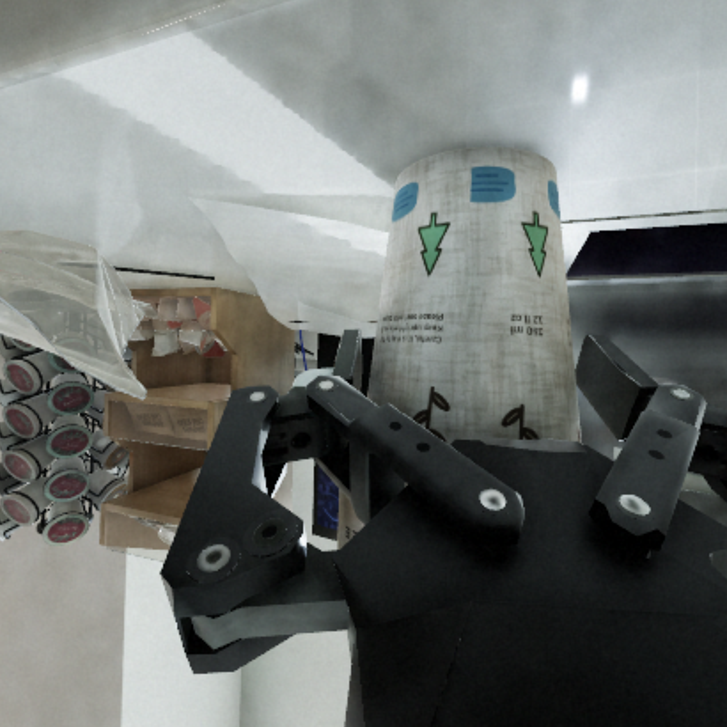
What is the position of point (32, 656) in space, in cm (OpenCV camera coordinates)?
(-83.1, 73.7, 107.1)

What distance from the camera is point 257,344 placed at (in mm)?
529

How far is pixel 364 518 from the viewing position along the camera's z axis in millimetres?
108

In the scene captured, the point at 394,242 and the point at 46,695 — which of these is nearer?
the point at 394,242

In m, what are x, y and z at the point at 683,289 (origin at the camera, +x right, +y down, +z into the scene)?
(0.272, -0.063, 0.331)

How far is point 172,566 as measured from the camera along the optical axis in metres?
0.069

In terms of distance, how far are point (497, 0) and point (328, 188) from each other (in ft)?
0.326

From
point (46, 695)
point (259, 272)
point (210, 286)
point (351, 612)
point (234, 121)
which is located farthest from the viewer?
point (46, 695)

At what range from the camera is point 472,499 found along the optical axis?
0.075 metres

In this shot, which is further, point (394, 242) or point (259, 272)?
point (259, 272)

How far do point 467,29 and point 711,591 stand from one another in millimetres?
112

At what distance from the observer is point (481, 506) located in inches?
2.90

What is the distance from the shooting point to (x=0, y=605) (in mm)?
1115

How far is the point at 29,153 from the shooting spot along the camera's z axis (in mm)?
141

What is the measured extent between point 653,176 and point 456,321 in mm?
96

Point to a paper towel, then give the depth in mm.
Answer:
[320,270], 318 mm

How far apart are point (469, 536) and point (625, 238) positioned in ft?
1.136

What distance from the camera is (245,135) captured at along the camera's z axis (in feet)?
0.402
